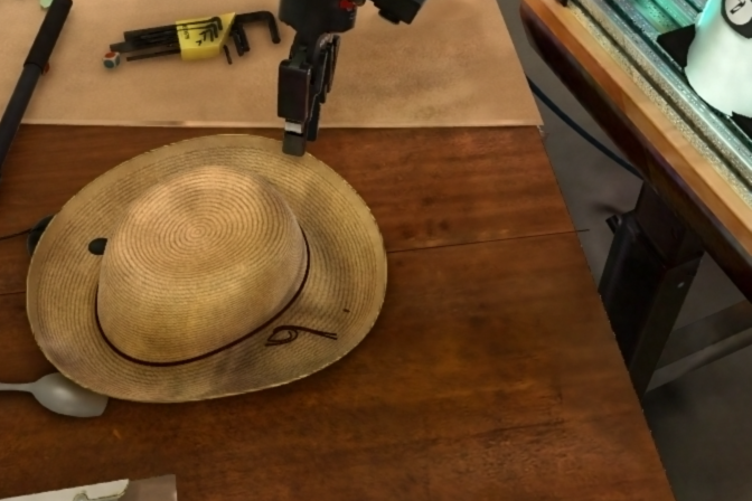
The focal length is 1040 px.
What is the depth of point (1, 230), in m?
1.06
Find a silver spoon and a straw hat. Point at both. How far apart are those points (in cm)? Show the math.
Silver spoon: pixel (46, 390), depth ≈ 90.8 cm
Straw hat: pixel (208, 262), depth ≈ 89.0 cm
Gap across the image ≈ 18.3 cm
Depth gap = 90.8 - 89.0 = 1.8 cm
Total distance = √(gap across the image² + depth gap²) = √(18.3² + 1.8²) = 18.4 cm
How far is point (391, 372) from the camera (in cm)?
94.2
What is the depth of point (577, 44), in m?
1.14
